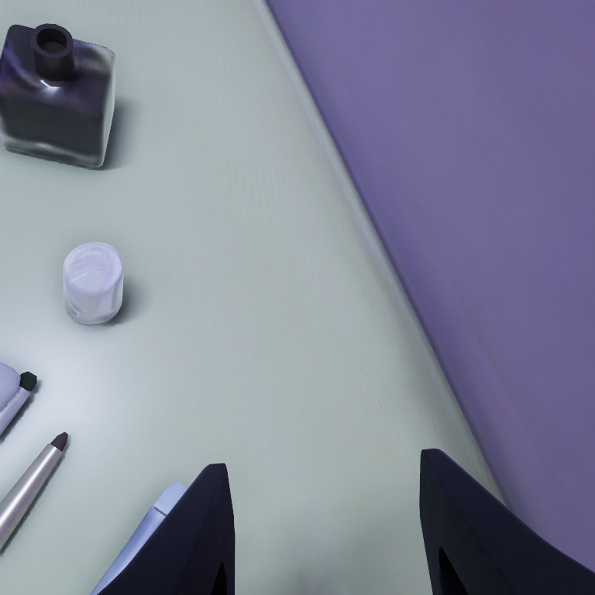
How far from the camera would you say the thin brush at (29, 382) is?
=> The camera depth at the thin brush at (29, 382) is 8.0 inches.
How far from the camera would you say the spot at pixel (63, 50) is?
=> The camera depth at the spot at pixel (63, 50) is 7.7 inches.
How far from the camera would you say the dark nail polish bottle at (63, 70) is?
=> The camera depth at the dark nail polish bottle at (63, 70) is 7.9 inches.
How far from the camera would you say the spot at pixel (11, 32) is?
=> The camera depth at the spot at pixel (11, 32) is 8.1 inches.
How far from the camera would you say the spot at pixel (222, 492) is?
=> The camera depth at the spot at pixel (222, 492) is 4.1 inches.
